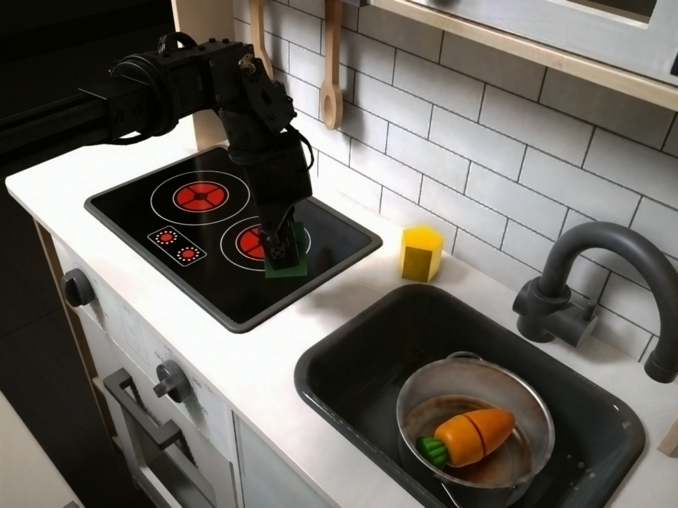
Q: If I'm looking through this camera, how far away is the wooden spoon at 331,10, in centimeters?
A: 57.0
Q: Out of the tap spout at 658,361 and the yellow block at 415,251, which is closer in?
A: tap spout
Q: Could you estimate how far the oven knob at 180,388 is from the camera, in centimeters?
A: 55.9
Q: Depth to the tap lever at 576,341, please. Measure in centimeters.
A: 50.6
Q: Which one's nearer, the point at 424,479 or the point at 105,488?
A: point at 424,479
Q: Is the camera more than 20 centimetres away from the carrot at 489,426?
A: Yes.
